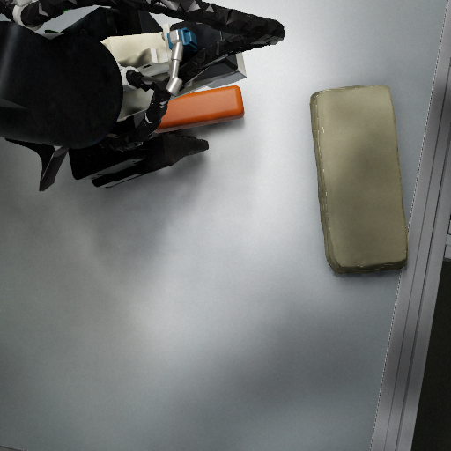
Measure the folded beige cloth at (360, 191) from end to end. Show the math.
True size ≈ 13.9 cm
Opposite edges: (349, 86), (369, 272)
Size in the image = √((369 − 349)² + (272 − 86)²) = 187 px
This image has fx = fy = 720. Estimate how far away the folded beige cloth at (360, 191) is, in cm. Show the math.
Distance = focal length × true size ÷ size in the image = 720 × 13.9 ÷ 187 = 53.5 cm
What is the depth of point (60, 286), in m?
0.565
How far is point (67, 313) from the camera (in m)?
0.563
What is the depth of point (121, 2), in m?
0.305
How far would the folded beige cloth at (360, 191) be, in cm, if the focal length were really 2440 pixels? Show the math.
Distance = focal length × true size ÷ size in the image = 2440 × 13.9 ÷ 187 = 181.4 cm
